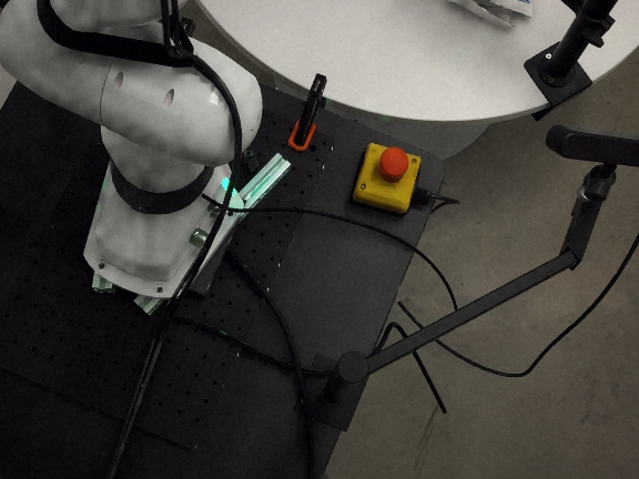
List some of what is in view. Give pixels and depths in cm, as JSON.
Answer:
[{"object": "emergency stop box", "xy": [377, 189], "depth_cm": 111.7}, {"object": "black stand", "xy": [555, 64], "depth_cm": 126.9}]

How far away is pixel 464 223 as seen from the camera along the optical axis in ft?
6.527

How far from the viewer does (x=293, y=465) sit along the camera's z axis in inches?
42.96

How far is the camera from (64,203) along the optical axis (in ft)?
3.777

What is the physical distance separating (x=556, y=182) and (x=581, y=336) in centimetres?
37.2

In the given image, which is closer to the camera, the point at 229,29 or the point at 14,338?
the point at 14,338

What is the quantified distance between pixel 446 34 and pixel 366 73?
0.143 metres

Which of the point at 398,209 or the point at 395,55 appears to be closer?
the point at 398,209

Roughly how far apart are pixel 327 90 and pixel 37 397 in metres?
0.599

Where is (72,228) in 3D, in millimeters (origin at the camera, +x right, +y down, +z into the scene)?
(-325, -14, 1143)

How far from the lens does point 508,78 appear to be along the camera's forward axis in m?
1.308

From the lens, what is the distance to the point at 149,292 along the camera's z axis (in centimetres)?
108.8

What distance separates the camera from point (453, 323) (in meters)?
0.894

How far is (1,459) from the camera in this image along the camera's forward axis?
1086 millimetres

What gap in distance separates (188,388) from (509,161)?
1184mm

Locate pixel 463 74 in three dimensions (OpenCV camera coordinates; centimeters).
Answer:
(22.2, -25.4, 130.8)

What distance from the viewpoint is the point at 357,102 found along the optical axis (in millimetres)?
1293

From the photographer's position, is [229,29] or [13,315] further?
[229,29]
